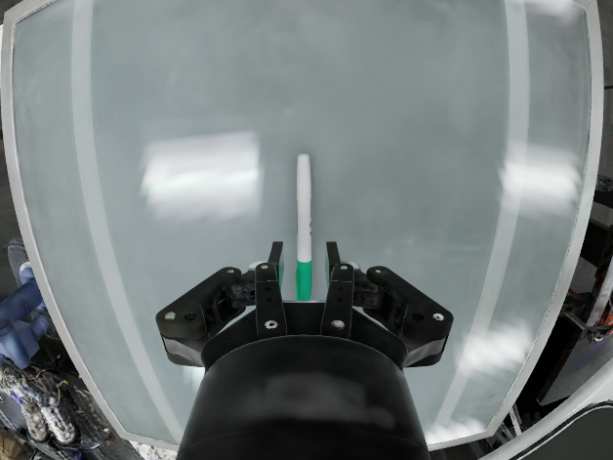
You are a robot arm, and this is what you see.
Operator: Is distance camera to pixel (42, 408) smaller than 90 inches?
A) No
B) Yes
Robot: B
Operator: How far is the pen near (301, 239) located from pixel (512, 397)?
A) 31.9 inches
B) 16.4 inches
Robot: B
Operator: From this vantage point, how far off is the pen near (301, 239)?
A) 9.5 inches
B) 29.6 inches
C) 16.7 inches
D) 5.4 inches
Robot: A
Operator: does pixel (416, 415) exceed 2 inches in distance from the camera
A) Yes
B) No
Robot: A
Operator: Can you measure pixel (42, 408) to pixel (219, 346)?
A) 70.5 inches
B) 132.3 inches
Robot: A
